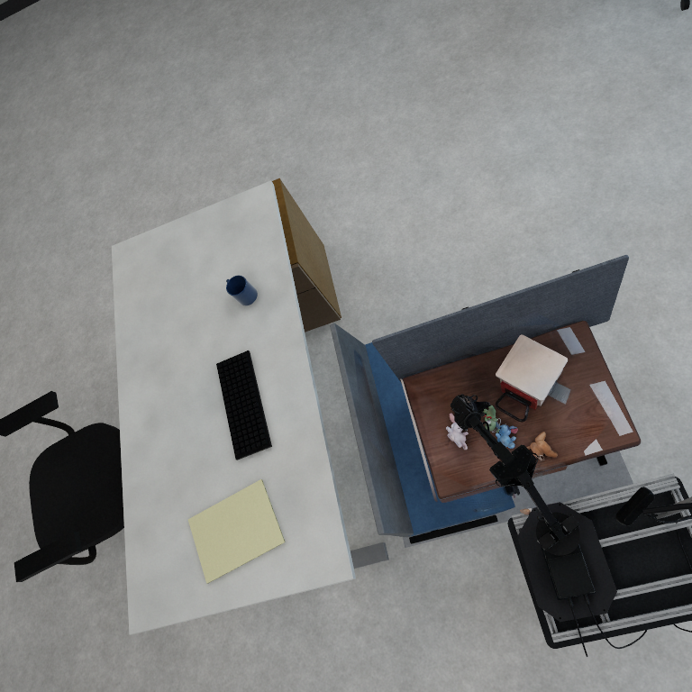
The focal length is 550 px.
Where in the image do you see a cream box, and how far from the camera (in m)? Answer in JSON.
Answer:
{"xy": [538, 379], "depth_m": 1.585}

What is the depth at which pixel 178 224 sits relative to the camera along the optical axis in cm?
227.3

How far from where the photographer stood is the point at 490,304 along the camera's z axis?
1.487 m

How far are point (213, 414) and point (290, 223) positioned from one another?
0.874 metres

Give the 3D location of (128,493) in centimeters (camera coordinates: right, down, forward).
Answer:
(-74.7, 50.6, 190.3)

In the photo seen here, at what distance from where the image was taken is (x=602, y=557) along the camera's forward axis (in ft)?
4.742

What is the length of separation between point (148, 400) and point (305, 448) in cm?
65.4

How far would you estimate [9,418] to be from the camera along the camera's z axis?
2.218 m

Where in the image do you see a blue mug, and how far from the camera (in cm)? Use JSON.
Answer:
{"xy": [240, 294], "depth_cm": 194.0}

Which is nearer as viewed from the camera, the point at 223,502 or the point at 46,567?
the point at 223,502

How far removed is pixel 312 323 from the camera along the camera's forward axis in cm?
266.1

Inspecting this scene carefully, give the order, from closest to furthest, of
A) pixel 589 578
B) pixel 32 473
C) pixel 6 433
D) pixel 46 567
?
pixel 589 578 → pixel 46 567 → pixel 6 433 → pixel 32 473

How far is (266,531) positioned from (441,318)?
839 mm

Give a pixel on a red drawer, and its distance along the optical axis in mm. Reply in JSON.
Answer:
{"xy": [531, 400], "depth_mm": 1586}

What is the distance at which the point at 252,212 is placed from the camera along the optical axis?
2.176 metres

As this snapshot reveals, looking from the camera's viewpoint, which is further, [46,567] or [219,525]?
[46,567]

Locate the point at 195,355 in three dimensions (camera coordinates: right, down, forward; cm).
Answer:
(-54.7, 3.4, 201.9)

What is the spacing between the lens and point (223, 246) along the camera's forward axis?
2.160 meters

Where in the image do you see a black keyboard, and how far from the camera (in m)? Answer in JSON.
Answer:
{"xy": [242, 410], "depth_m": 1.862}

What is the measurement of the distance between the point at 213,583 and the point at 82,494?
0.866 m

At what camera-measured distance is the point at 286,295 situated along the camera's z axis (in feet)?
6.531
